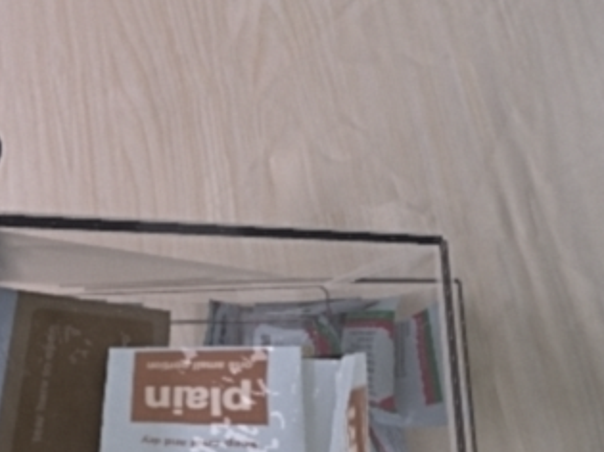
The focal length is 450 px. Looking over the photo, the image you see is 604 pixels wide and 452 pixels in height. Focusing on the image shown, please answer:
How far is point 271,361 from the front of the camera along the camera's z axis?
0.137 meters

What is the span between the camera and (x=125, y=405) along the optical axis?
145mm

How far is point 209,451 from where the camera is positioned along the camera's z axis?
0.133m

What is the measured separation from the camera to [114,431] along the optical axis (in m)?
0.144

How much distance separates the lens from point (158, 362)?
0.145m

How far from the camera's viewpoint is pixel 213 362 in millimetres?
141
